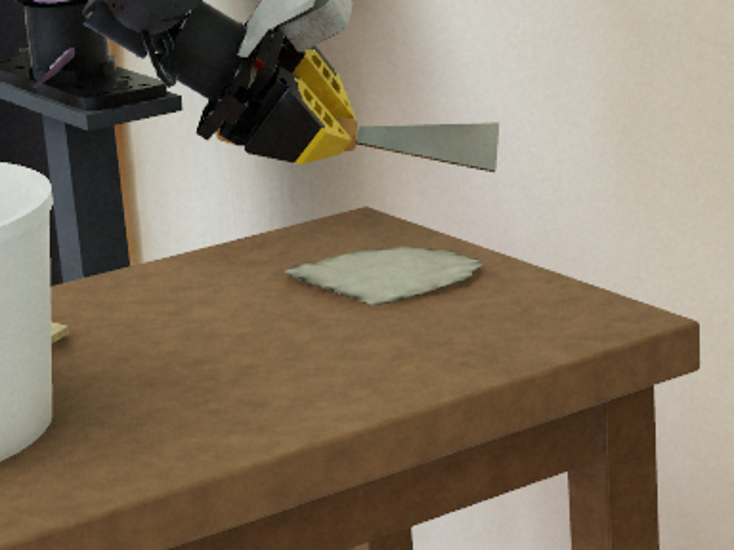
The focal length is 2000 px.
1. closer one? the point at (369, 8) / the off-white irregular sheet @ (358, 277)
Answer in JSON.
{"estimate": "off-white irregular sheet @ (358, 277)"}
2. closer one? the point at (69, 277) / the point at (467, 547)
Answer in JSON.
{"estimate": "point at (69, 277)"}
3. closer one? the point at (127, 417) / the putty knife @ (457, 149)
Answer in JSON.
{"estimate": "point at (127, 417)"}
